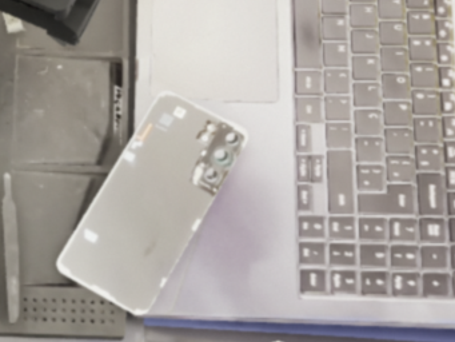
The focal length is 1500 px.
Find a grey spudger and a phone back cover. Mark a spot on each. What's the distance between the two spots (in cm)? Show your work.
Grey spudger: pixel (10, 211), depth: about 96.0 cm
Phone back cover: pixel (170, 186), depth: about 96.5 cm
Offset in the image plane: about 10.4 cm
Depth offset = 96.5 - 96.0 = 0.5 cm
Straight-line distance = sqrt(offset in the image plane^2 + depth offset^2) = sqrt(10.4^2 + 0.5^2) = 10.4 cm
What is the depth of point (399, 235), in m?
0.942
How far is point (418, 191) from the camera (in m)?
0.953
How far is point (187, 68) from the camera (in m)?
1.000
